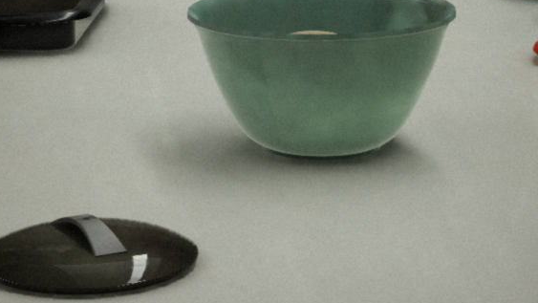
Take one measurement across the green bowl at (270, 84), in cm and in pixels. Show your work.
Real size ~ 13.5 cm
Opposite edges: (211, 72), (430, 72)
Size in the image = 430 - 211 = 219 px
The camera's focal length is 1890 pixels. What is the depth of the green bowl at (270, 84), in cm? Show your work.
Distance = focal length * real size / size in the image = 1890 * 13.5 / 219 = 116.5 cm
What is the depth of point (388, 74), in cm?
112.9
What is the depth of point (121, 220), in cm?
100.9
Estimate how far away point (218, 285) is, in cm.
94.1
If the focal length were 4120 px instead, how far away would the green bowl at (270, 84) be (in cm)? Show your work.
Distance = focal length * real size / size in the image = 4120 * 13.5 / 219 = 254.0 cm
